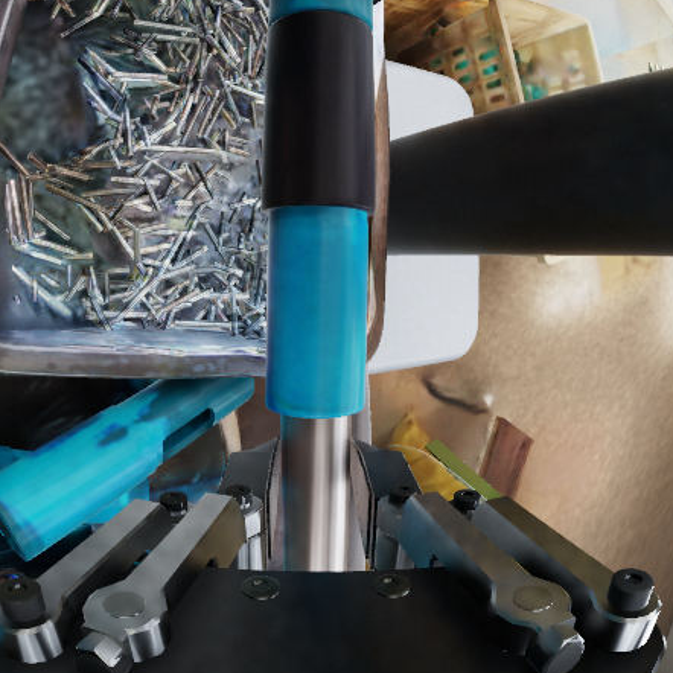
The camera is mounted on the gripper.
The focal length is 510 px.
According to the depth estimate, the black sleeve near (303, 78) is 126 mm from the camera.
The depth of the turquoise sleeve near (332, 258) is 134 mm.
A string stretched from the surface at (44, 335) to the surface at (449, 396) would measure 1093 mm.
